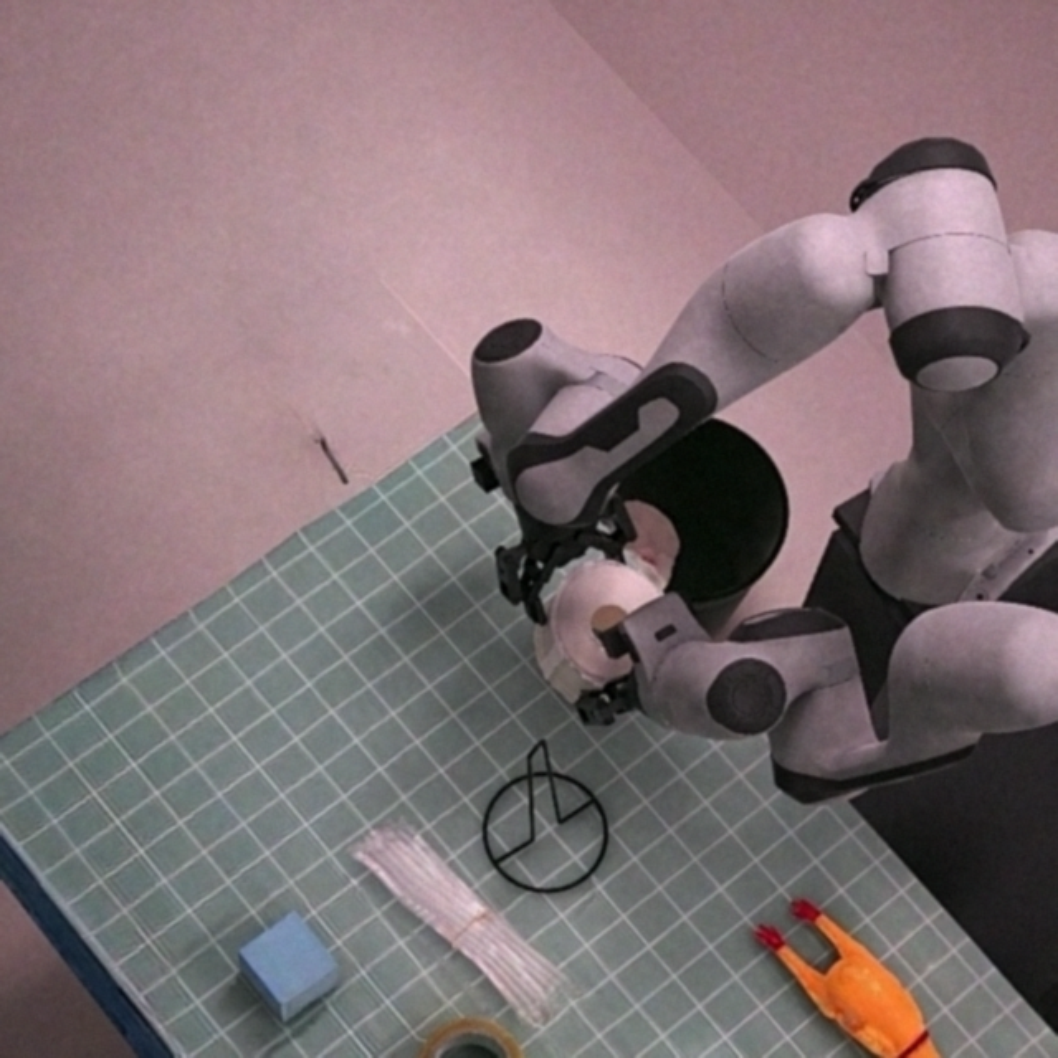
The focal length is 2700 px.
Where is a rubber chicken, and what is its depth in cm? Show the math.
Location: (865, 1005)
Endpoints: (826, 1015), (876, 962)
Apparent size = √((876 − 826)² + (1015 − 962)²) = 73 px
True size ≈ 7.1 cm
Depth = focal length × true size / apparent size = 2700 × 7.1 / 73 = 262.6 cm
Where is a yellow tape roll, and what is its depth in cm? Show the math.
Location: (485, 1032)
Endpoints: (428, 1038), (514, 1038)
Apparent size = 514 − 428 = 86 px
True size ≈ 8.2 cm
Depth = focal length × true size / apparent size = 2700 × 8.2 / 86 = 257.4 cm
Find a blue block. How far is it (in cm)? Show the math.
Location: (280, 962)
Endpoints: (257, 990), (320, 942)
Apparent size = √((320 − 257)² + (990 − 942)²) = 79 px
True size ≈ 8.1 cm
Depth = focal length × true size / apparent size = 2700 × 8.1 / 79 = 276.8 cm
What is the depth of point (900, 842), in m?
3.32
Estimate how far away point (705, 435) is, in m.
3.42
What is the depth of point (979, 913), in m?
3.29
